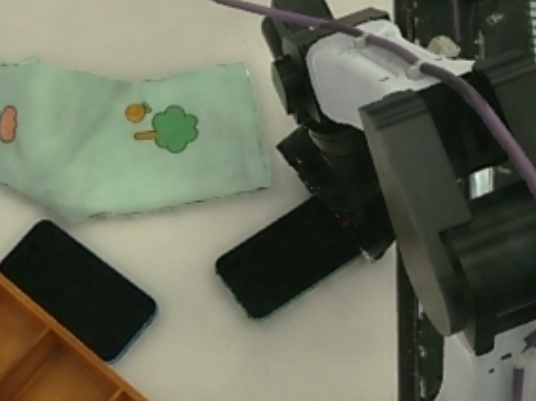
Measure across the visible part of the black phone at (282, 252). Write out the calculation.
Real span ≈ 7.2 cm
Endpoints: (265, 227), (308, 292)
Span in pixels = √((308 − 265)² + (292 − 227)²) = 78 px
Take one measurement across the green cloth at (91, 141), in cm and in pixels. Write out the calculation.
Real span ≈ 13.8 cm
Endpoints: (89, 217), (94, 74)
Span in pixels = √((94 − 89)² + (217 − 74)²) = 143 px
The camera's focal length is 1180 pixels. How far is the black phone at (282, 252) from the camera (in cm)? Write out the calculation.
Depth = focal length × real span ÷ span in pixels = 1180 × 7.2 ÷ 78 = 108.9 cm
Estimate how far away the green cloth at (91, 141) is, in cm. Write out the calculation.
Depth = focal length × real span ÷ span in pixels = 1180 × 13.8 ÷ 143 = 113.9 cm
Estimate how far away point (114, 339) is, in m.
1.01
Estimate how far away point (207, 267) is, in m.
1.05
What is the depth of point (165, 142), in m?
1.11
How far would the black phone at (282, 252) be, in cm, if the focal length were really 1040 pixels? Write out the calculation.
Depth = focal length × real span ÷ span in pixels = 1040 × 7.2 ÷ 78 = 96.0 cm
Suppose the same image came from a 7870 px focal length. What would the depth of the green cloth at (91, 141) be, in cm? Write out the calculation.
Depth = focal length × real span ÷ span in pixels = 7870 × 13.8 ÷ 143 = 759.5 cm
